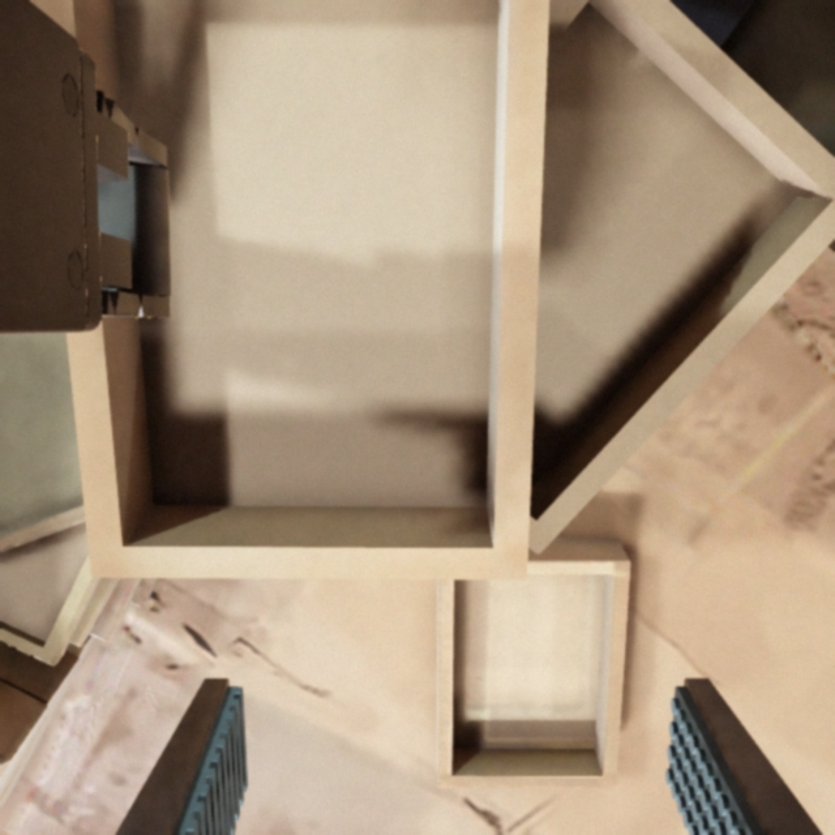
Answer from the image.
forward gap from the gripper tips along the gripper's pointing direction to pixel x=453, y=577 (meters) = 0.08
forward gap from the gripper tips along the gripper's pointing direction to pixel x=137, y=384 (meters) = 0.11
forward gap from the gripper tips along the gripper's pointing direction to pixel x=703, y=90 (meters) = 0.17
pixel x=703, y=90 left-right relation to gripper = right
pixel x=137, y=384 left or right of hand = left
